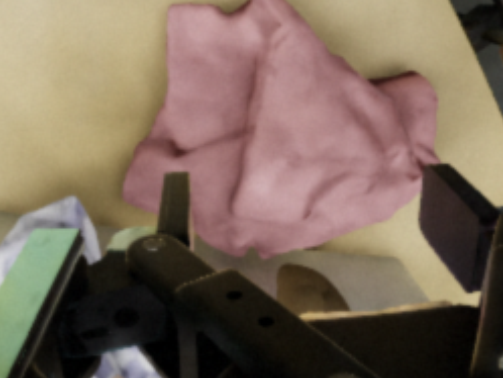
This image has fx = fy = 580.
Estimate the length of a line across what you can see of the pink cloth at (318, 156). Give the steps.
True span ≈ 18.2 cm
Endpoints: (167, 79), (407, 202)
Span in the image = √((407 - 167)² + (202 - 79)²) = 270 px
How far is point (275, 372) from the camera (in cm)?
7.3
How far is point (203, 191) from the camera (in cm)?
38.2
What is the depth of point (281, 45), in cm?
35.3
